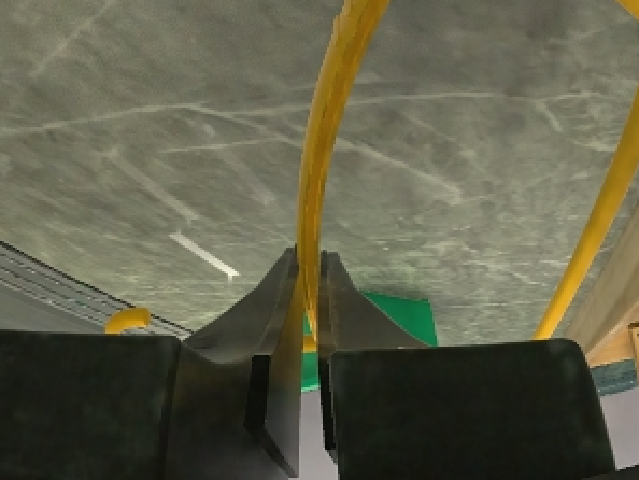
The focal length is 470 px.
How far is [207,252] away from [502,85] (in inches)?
8.69

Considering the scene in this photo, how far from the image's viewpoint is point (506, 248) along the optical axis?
31.9 cm

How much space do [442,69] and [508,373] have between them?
0.159m

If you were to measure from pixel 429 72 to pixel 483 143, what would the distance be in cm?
5.7

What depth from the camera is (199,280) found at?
0.365m

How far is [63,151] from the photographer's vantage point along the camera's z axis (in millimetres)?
207

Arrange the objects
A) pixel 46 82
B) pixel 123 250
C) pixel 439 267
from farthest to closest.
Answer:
pixel 439 267, pixel 123 250, pixel 46 82

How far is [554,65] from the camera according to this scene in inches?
6.33

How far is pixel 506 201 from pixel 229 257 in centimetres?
18.8

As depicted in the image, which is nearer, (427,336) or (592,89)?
(592,89)

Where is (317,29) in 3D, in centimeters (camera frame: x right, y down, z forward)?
(-0.1, -7.3, 15.1)

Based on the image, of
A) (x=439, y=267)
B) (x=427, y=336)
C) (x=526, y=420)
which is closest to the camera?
(x=526, y=420)

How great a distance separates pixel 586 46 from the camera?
14.9 cm

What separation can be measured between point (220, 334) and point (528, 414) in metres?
0.059

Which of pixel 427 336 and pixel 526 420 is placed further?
pixel 427 336

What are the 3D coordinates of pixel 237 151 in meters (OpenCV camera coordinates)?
(-0.039, -0.041, 0.215)

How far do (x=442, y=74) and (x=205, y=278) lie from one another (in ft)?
0.832

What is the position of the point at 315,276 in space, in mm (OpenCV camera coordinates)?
(-1, 11, 134)

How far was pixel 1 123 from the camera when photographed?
18.4 cm

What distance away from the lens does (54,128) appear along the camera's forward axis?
191 millimetres

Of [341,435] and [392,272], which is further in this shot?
[392,272]

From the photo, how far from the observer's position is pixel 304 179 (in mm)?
99

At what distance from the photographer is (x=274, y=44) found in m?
0.157
